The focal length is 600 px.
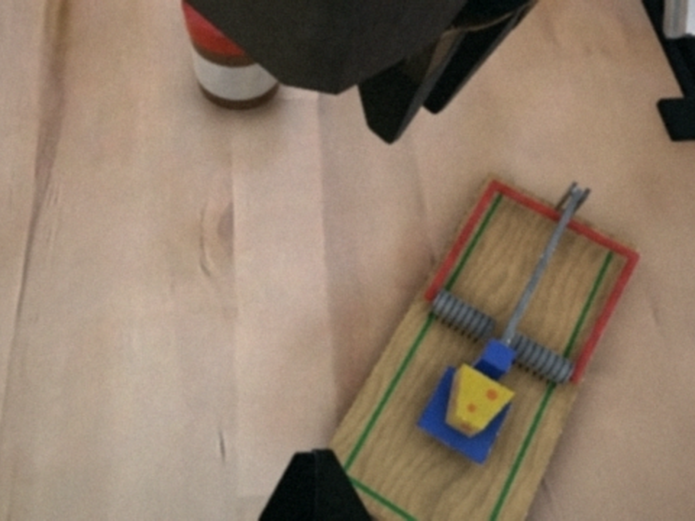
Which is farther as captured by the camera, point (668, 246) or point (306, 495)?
point (668, 246)

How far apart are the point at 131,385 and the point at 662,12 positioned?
1.191ft

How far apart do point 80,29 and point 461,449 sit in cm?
28.7

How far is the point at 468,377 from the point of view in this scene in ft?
0.699

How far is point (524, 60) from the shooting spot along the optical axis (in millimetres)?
338

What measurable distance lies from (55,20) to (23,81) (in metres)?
0.045

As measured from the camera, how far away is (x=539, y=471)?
230mm

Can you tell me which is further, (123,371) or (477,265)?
(477,265)

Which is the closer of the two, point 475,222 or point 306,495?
point 306,495

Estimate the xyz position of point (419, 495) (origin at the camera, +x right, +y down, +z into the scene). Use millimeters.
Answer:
(26, 86, 222)

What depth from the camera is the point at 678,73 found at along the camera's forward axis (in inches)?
13.43

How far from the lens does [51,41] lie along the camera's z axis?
314 mm

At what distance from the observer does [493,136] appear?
1.026ft

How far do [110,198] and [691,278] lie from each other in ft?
0.892

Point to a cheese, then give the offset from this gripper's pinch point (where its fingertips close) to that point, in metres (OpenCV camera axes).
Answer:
(479,390), offset (0.052, 0.008, 0.110)

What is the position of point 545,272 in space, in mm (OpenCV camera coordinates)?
(86, 5, 268)

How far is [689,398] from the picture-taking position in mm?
261

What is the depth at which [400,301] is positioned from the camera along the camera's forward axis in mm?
267
